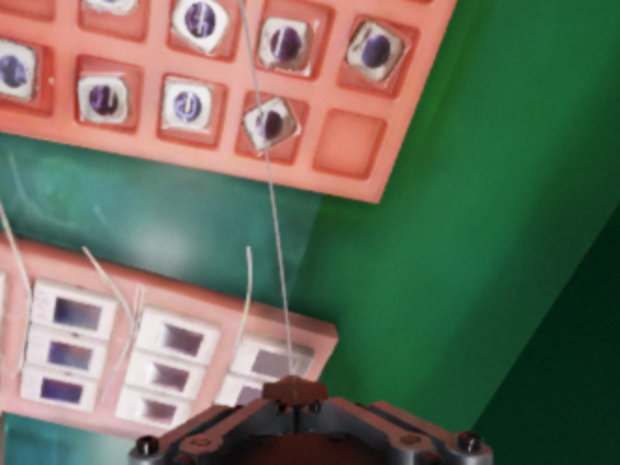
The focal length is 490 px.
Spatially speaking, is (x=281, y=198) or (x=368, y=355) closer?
(x=281, y=198)

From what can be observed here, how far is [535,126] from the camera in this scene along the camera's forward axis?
52.8cm

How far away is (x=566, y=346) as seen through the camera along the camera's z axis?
642 millimetres

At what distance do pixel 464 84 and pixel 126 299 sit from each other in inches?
15.49

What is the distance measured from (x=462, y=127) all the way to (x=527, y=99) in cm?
6.1

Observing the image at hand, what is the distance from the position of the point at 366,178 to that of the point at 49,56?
0.997ft

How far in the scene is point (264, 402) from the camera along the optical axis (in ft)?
0.47

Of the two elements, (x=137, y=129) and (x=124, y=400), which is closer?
(x=137, y=129)

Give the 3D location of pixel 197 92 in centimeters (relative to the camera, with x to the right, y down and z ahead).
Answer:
(-10.2, -11.9, 44.9)

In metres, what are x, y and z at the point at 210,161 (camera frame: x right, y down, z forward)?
(-0.096, -0.063, 0.470)

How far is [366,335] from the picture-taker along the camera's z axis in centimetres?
60.2

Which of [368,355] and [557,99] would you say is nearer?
[557,99]

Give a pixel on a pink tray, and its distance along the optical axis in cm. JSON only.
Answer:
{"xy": [75, 318], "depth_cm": 49.3}

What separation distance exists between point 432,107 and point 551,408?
1.472ft

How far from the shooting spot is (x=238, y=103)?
1.491 ft

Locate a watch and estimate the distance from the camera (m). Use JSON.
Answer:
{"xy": [277, 53], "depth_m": 0.446}

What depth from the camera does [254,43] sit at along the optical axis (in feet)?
1.44

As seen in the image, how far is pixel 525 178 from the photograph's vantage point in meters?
0.55

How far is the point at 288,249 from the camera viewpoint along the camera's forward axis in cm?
54.5
